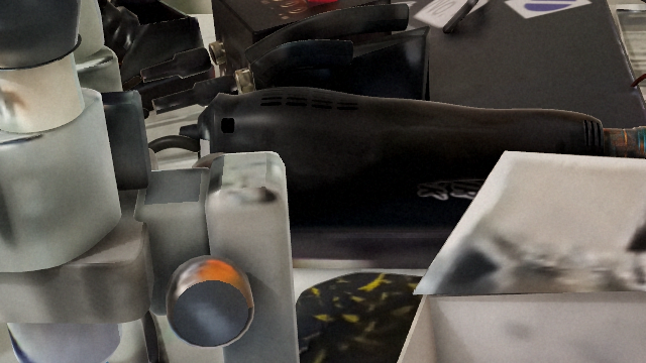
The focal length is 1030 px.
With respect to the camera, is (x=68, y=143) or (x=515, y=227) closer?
(x=68, y=143)

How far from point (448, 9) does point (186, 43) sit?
0.697ft

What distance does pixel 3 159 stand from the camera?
0.295 metres

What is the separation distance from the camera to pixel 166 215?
0.337 meters

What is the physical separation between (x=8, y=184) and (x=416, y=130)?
288 millimetres

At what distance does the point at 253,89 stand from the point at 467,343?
0.947 ft

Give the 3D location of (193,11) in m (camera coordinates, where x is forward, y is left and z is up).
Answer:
(1.049, 0.132, 0.174)

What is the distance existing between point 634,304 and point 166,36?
448 millimetres

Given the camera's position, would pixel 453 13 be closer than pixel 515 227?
No

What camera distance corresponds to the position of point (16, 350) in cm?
36.5

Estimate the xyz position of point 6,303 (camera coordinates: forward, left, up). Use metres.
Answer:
(0.327, 0.101, -0.039)

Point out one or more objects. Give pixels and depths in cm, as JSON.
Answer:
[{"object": "black cord", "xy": [195, 148], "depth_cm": 56.9}]

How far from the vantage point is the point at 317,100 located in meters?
0.556

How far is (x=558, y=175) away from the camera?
0.383 meters

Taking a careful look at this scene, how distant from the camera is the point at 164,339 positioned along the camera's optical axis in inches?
20.49

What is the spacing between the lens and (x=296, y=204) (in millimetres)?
575

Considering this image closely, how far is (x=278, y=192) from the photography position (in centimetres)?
33.4

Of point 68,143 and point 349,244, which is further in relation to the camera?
point 349,244
